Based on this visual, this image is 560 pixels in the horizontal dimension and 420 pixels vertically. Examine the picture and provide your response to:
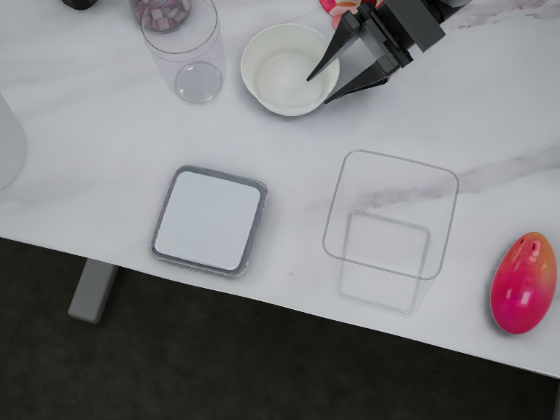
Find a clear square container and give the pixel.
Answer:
(368, 232)

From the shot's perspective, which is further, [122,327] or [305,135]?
[122,327]

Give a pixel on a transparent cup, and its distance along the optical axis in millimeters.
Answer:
(200, 76), 969 millimeters

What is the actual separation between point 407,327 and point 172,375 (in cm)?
82.1

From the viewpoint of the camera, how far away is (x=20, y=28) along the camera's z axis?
1109mm

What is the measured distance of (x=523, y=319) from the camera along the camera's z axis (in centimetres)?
90.8

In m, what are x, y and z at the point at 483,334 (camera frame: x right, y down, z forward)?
(0.230, 0.141, 0.952)

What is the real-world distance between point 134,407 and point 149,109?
0.794 m

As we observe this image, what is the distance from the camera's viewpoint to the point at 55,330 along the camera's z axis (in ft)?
5.616

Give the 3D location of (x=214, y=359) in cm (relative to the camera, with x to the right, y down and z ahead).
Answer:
(-13.0, 29.7, 167.7)

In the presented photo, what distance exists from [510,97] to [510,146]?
0.215ft

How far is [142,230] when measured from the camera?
101.2 centimetres

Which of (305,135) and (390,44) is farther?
(305,135)

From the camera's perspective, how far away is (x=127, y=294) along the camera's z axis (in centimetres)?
172.9

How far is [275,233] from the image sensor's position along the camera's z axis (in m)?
1.002

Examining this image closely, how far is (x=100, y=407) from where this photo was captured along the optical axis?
65.28 inches

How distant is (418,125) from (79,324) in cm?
95.2

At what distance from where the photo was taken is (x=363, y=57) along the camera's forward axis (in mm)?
1071

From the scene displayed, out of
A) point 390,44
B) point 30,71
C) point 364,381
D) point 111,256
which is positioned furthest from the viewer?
point 364,381
